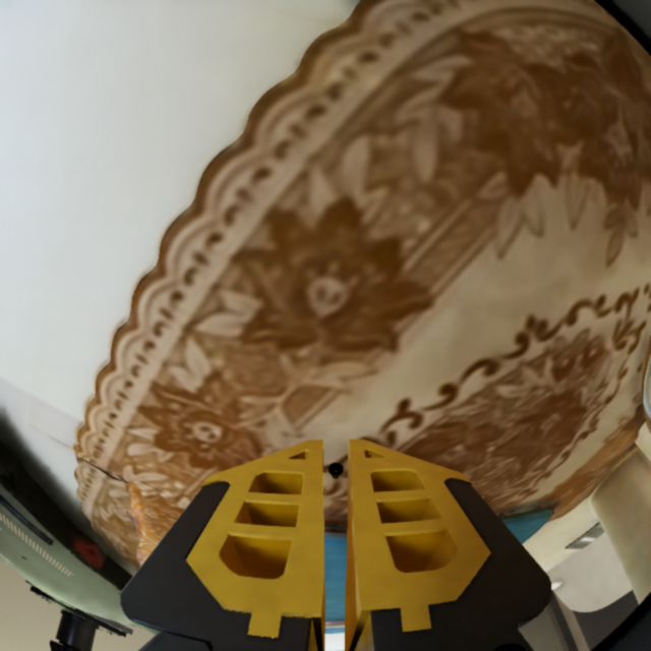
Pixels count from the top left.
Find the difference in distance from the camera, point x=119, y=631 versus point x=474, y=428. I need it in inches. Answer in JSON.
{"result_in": 7.9}
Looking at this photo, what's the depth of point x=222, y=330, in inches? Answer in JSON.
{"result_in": 3.3}
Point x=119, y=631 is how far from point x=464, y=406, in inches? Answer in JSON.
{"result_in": 26.9}
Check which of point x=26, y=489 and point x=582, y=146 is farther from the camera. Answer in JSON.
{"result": "point x=26, y=489"}
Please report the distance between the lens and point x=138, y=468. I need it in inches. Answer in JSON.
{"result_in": 4.2}
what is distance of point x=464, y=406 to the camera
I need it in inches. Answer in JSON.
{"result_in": 4.0}
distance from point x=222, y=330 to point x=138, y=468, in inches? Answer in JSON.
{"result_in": 3.0}
